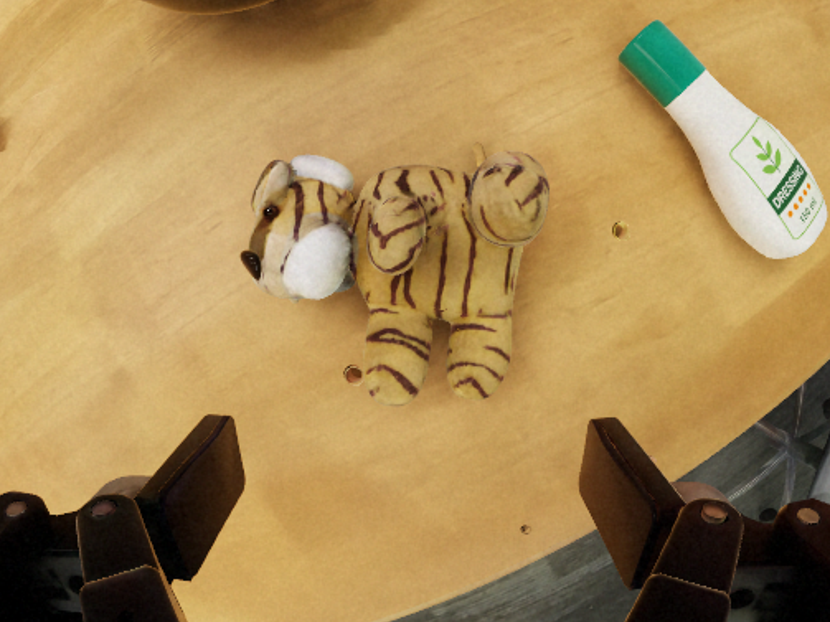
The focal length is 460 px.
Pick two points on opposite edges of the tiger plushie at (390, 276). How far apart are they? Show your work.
Real span ≈ 10.8 cm
Edge pixels: (257, 285), (519, 268)
Apparent span = √((519 - 257)² + (285 - 268)²) = 263 px
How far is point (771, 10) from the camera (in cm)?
21.6
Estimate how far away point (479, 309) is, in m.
0.191
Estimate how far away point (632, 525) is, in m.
0.075
